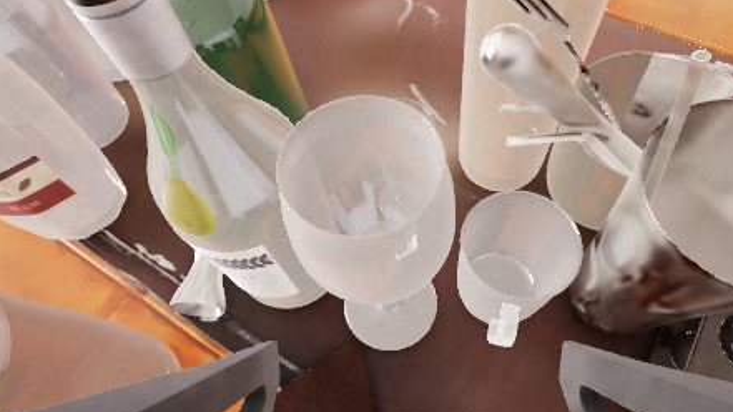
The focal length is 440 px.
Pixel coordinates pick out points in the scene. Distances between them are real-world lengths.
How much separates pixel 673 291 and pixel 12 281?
0.473 meters

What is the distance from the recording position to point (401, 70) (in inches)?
17.63

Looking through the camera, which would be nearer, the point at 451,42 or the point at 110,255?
the point at 110,255

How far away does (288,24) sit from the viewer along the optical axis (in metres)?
0.496

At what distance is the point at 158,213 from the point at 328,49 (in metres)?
0.233

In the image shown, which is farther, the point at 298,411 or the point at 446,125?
the point at 446,125

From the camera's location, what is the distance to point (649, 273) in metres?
0.197

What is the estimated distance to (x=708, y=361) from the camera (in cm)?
23.9

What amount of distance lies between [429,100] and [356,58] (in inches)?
3.65

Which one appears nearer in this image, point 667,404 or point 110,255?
point 667,404

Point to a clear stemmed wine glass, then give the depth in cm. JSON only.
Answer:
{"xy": [338, 166], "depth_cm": 23.2}

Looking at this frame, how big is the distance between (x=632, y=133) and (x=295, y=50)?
1.095ft

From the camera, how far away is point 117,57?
0.167 metres

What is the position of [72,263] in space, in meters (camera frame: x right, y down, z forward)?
(-0.243, 0.049, 0.387)

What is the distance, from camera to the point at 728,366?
0.236 m

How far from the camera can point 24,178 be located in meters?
0.315

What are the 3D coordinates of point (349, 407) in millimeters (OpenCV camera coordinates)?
(-10, 139, 301)

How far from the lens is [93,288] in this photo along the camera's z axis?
0.374 meters
